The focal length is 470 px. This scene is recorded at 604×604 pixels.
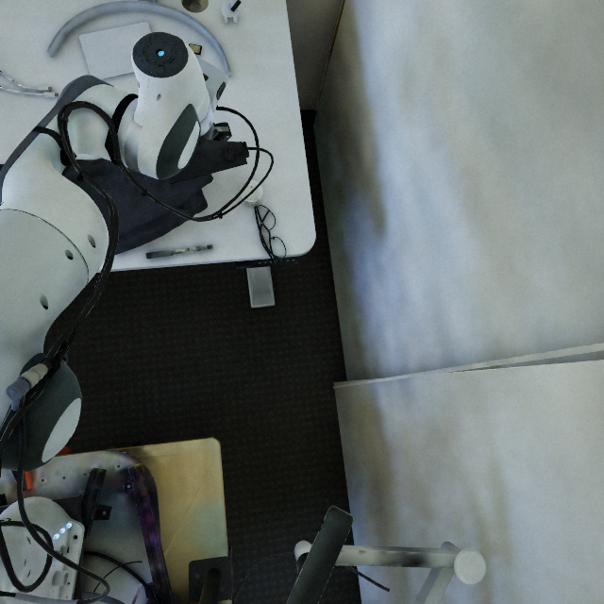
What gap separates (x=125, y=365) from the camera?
170.6 centimetres

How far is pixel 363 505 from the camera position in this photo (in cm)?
147.7

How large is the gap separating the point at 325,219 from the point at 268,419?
80.5cm

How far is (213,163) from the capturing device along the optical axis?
0.774 m

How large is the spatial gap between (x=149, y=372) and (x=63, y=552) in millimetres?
894

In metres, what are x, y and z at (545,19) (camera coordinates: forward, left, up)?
(0.544, -0.278, 0.324)

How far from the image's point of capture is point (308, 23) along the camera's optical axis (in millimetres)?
1410

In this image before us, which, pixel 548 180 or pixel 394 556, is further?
pixel 394 556

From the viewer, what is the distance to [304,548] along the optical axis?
0.634 meters

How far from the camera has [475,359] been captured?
784 mm

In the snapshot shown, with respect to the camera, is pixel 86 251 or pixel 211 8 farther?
pixel 211 8

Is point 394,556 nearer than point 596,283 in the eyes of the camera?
No

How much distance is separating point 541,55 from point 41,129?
600mm

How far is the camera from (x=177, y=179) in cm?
77.2

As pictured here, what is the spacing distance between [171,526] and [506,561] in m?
0.630

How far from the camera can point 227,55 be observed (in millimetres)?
1134

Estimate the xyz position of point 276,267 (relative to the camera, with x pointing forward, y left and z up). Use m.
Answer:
(1.838, 0.100, 0.133)
